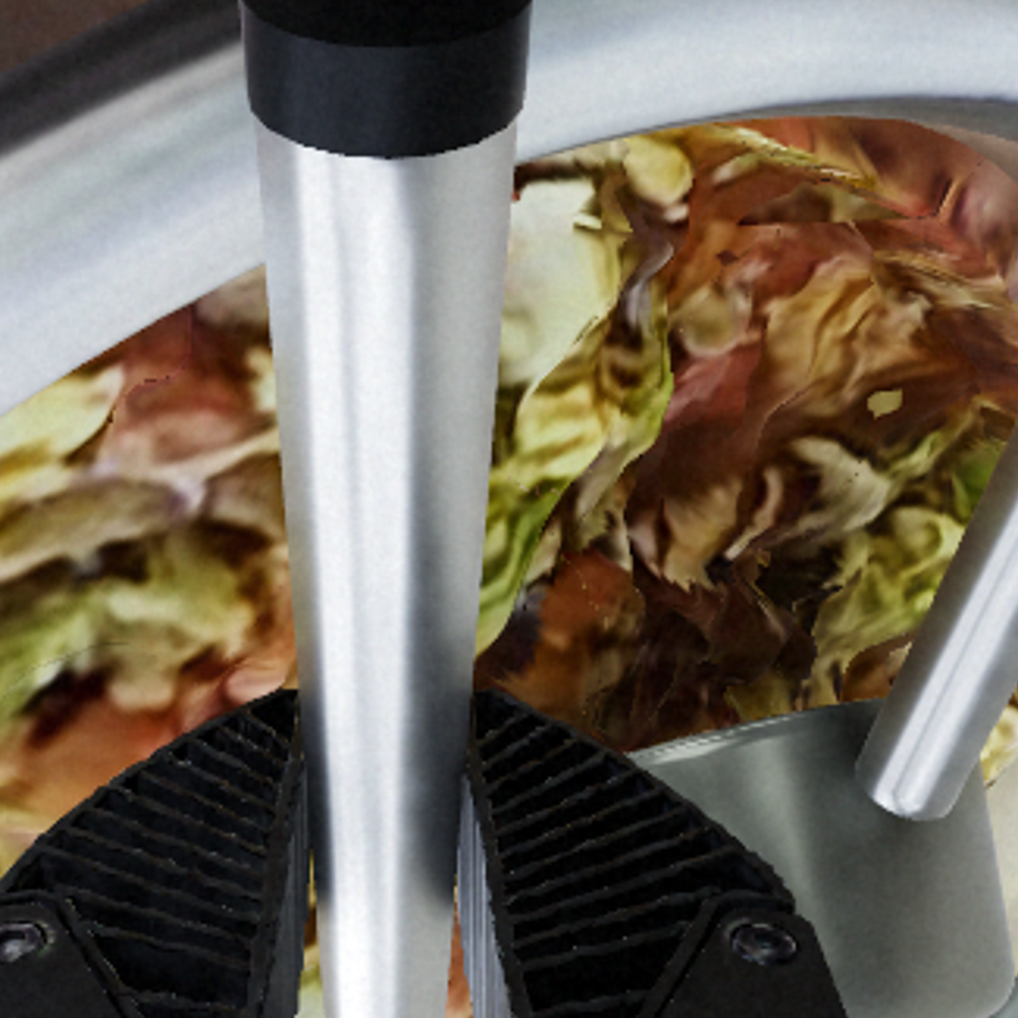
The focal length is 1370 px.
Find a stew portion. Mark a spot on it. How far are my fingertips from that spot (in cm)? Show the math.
Where the fingertips would meet: pixel (382, 784), depth ≈ 16.0 cm
Stew portion: pixel (778, 433), depth ≈ 34.1 cm
Forward = object depth - fingertip depth = 34.1 - 16.0 = 18.1 cm
Right of the fingertips ≈ 9.9 cm
Down from the fingertips ≈ -5.5 cm
Total distance = sqrt(forward^2 + right^2 + down^2) = sqrt(18.1^2 + 9.9^2 + (-5.5)^2) = 21.4 cm
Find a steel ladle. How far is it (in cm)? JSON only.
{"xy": [402, 477], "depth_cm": 10.2}
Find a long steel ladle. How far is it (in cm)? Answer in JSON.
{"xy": [897, 931], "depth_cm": 27.3}
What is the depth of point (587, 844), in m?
0.125
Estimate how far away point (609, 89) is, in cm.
16.0
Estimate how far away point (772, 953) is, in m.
0.111
